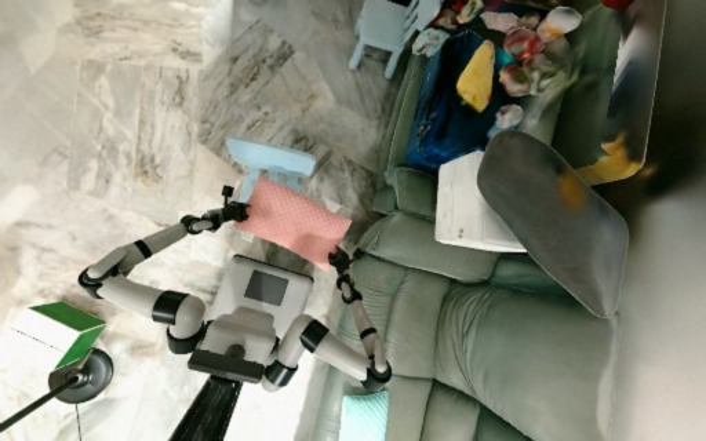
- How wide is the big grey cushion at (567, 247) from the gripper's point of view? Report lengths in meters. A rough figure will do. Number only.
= 0.3
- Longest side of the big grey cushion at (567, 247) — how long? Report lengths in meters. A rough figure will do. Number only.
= 0.7
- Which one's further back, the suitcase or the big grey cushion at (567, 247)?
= suitcase
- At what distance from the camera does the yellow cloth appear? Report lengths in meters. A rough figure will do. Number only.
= 1.2
